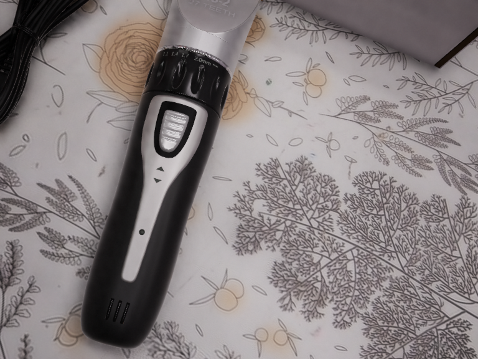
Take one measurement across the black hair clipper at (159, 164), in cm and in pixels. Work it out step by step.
True size: about 3.3 cm
Endpoints: (125, 153), (201, 178)
Apparent size = sqrt((201 - 125)^2 + (178 - 153)^2) = 80 px
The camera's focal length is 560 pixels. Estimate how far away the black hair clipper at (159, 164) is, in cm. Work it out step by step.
Distance from the camera = focal length * true size / apparent size = 560 * 3.3 / 80 = 23.1 cm
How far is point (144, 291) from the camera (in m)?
0.213
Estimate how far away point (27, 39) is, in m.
0.250
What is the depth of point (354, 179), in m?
0.277
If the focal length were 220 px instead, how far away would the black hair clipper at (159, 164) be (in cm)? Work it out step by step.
Distance from the camera = focal length * true size / apparent size = 220 * 3.3 / 80 = 9.1 cm
